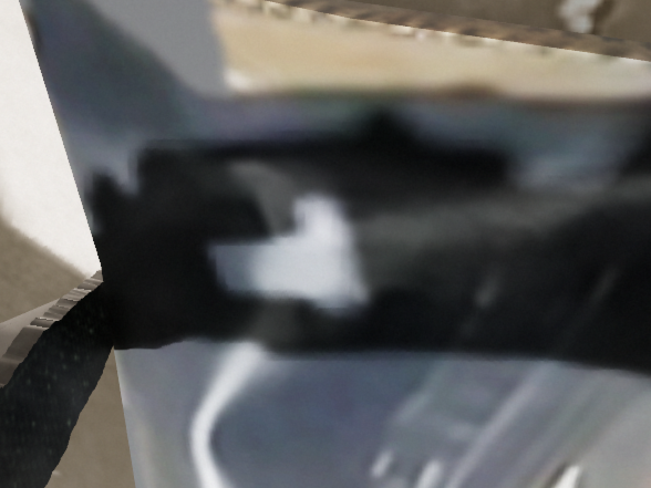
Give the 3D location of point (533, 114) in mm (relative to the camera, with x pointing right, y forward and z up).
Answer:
(22, 72, 14)

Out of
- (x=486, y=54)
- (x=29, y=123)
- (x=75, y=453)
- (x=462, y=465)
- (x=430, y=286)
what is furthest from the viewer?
(x=75, y=453)

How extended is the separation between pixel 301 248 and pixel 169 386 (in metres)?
0.043

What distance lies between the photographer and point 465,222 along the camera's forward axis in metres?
0.085

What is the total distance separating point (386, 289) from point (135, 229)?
3.9 cm

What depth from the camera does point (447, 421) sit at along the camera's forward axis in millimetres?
112

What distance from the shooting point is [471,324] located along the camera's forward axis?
9.8 centimetres

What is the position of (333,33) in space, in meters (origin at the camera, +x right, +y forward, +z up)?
(0.001, 0.072, 0.022)

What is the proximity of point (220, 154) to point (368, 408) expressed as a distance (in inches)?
2.05

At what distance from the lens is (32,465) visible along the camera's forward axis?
86mm

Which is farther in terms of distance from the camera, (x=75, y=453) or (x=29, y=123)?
(x=75, y=453)

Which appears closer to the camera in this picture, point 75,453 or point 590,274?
point 590,274

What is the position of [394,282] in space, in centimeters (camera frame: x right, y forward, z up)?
(1.0, 9.6, -0.6)

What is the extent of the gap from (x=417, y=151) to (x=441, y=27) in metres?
0.015

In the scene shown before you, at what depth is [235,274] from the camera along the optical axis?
0.338ft

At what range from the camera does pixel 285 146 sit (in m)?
0.084

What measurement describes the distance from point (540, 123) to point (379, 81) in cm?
1.8

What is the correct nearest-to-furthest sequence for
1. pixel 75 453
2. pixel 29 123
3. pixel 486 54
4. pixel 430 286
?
1. pixel 486 54
2. pixel 430 286
3. pixel 29 123
4. pixel 75 453

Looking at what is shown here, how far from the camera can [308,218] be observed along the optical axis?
91 millimetres

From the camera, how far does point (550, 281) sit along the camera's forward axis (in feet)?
0.291

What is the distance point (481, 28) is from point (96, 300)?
74 mm

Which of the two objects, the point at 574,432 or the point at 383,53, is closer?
the point at 383,53

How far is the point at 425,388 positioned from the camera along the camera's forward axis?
0.359 ft
